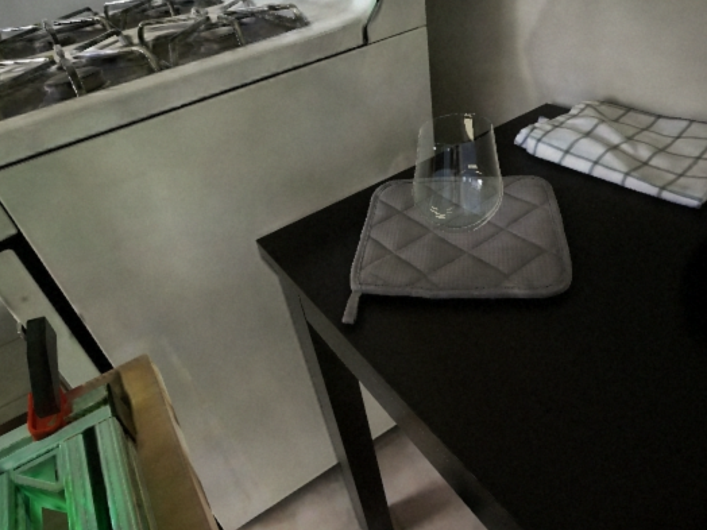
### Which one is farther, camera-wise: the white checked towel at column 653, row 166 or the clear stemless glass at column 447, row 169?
The white checked towel

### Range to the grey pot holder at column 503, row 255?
Roughly 48.1 cm

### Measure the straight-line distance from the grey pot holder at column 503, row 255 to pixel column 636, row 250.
Roughly 12.3 cm

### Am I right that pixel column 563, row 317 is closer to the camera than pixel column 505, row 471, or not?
Nope

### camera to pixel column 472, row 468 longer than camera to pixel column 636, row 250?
Nope

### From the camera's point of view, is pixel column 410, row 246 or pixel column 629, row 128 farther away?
Pixel column 629, row 128

